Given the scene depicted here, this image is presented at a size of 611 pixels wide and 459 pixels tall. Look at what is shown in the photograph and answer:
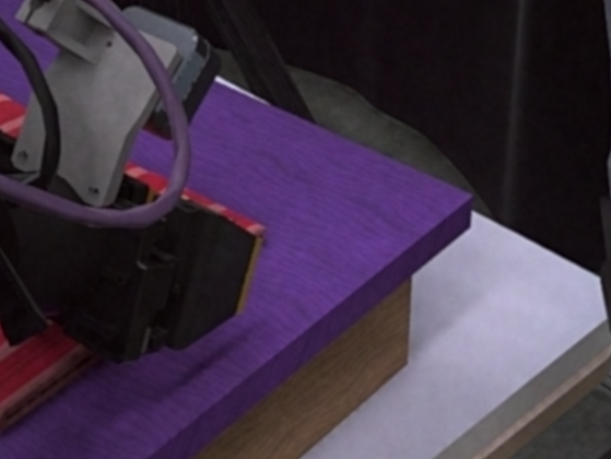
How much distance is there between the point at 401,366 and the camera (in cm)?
88.9

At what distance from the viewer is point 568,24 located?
5.872 ft

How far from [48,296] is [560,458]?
1168 mm

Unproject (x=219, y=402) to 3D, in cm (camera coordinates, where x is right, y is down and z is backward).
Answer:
(-3.6, 7.3, -71.5)

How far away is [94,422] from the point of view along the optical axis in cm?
70.3

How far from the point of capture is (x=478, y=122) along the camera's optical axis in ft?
6.776

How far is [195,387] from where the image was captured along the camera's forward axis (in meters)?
0.720

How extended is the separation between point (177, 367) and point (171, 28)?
15.2 centimetres

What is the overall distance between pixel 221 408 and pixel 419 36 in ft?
4.782

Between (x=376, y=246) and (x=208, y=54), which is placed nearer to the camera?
(x=208, y=54)

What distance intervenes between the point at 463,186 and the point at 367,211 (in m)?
1.317

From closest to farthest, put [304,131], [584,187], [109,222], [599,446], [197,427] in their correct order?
1. [109,222]
2. [197,427]
3. [304,131]
4. [599,446]
5. [584,187]

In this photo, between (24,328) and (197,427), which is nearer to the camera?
(24,328)

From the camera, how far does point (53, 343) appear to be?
2.391 feet

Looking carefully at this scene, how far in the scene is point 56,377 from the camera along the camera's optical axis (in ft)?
2.341

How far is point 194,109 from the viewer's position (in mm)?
673

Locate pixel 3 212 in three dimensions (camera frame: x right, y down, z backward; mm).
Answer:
(-112, -6, -631)

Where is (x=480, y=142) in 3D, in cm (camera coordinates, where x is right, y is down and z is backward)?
(21.4, -10.6, -206.9)

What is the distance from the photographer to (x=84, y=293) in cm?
66.7

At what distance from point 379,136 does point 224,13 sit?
27.6 cm

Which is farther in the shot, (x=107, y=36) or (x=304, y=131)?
(x=304, y=131)

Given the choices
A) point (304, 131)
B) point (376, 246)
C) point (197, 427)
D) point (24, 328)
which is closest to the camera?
point (24, 328)

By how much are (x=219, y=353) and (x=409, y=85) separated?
147.8 cm
